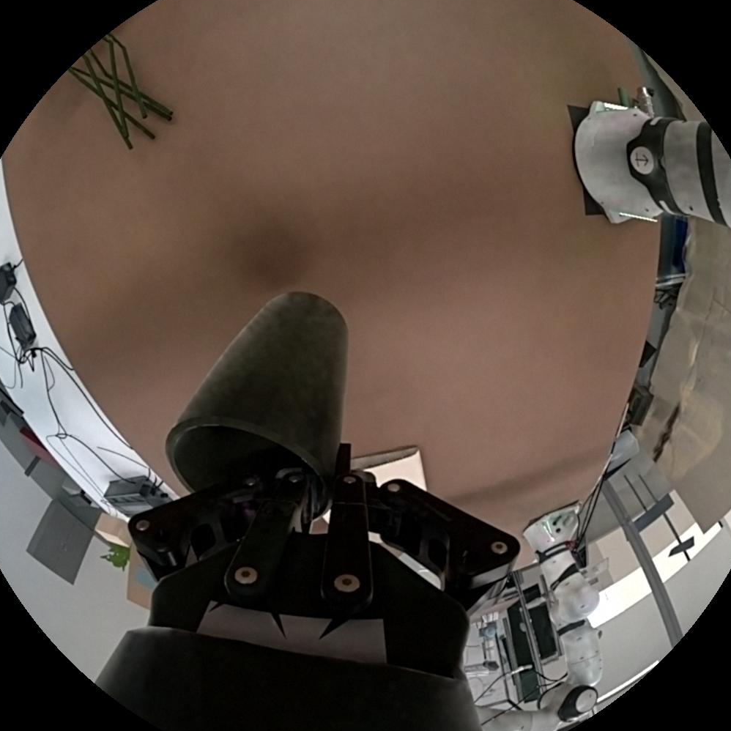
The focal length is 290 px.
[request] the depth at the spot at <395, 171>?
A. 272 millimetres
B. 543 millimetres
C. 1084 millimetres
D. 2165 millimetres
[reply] A. 272 millimetres
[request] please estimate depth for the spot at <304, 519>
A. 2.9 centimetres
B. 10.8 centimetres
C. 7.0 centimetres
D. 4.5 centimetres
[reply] B. 10.8 centimetres
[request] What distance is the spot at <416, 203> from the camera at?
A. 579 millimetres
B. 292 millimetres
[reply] B. 292 millimetres
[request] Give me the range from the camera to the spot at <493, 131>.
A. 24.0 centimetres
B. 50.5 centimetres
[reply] A. 24.0 centimetres
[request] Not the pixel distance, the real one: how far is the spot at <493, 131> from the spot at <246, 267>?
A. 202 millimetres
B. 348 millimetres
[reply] B. 348 millimetres
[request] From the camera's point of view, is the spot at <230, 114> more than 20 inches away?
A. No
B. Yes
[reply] A. No
